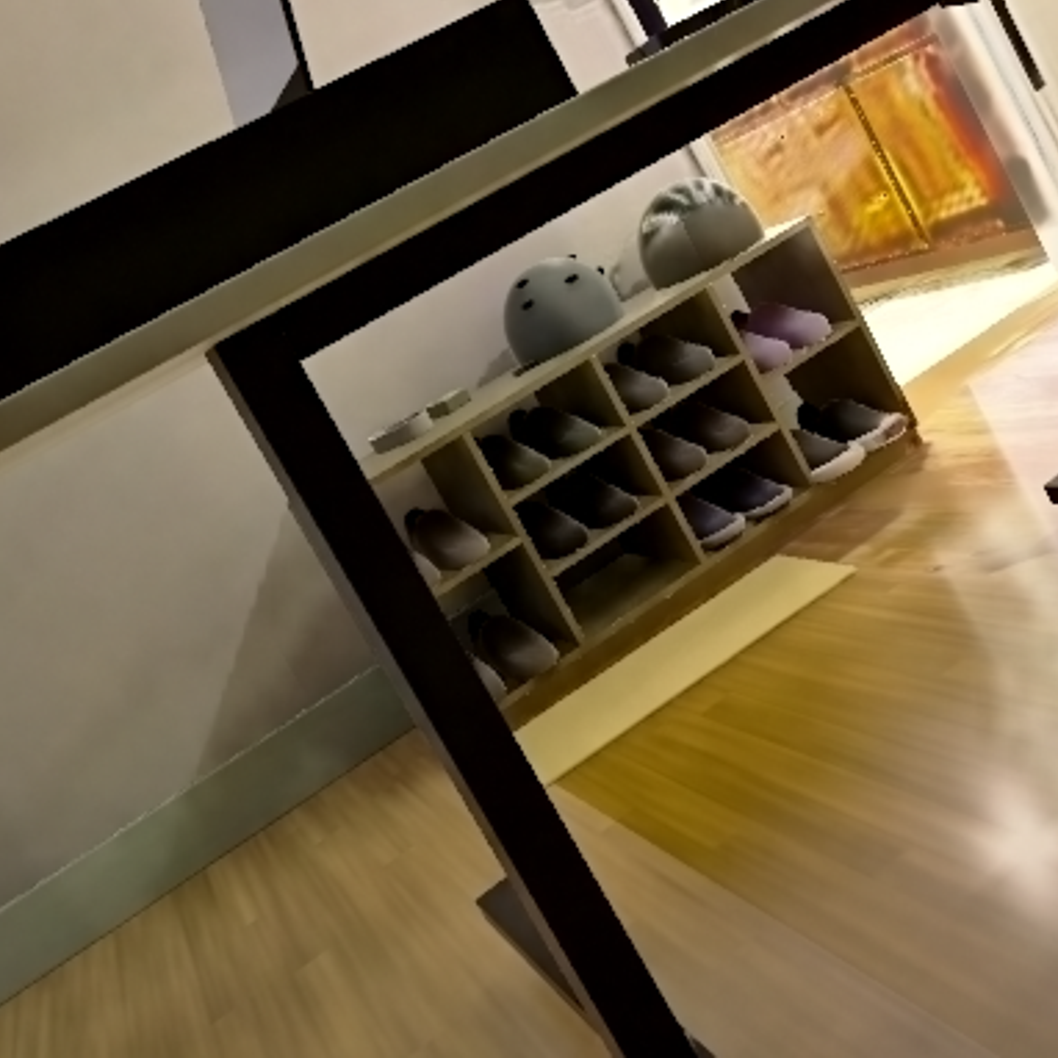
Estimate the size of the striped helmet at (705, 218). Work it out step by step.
Real size ≈ 22.0 cm
Edge pixels: (637, 253), (744, 199)
Apparent size = sqrt((744 - 637)^2 + (253 - 199)^2) = 120 px
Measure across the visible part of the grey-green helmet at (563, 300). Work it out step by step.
Real size ≈ 20.4 cm
Edge pixels: (504, 331), (607, 279)
Apparent size = sqrt((607 - 504)^2 + (331 - 279)^2) = 115 px
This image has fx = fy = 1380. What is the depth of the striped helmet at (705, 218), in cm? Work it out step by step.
Distance = focal length * real size / apparent size = 1380 * 22.0 / 120 = 253.0 cm
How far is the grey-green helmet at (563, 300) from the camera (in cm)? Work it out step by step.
Distance = focal length * real size / apparent size = 1380 * 20.4 / 115 = 244.8 cm
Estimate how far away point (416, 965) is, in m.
1.629
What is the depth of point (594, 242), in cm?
266.3
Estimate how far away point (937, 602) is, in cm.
182.3
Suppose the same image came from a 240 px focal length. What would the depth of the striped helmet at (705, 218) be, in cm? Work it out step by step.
Distance = focal length * real size / apparent size = 240 * 22.0 / 120 = 44.0 cm
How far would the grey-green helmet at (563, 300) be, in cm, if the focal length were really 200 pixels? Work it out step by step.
Distance = focal length * real size / apparent size = 200 * 20.4 / 115 = 35.5 cm
